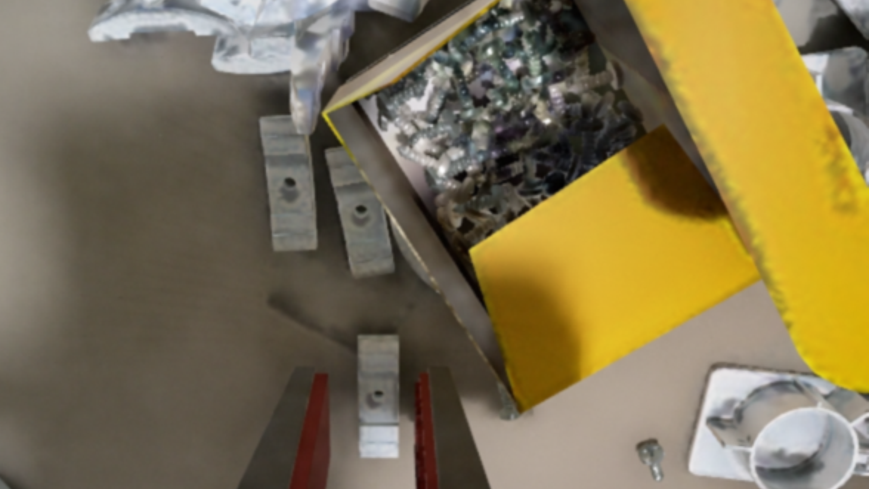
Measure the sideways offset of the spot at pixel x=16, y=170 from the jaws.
left: 3 inches

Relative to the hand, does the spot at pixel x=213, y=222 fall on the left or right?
left

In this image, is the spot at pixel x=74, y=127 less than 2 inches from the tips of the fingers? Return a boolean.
false

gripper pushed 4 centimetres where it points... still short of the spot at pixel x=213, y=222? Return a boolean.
false

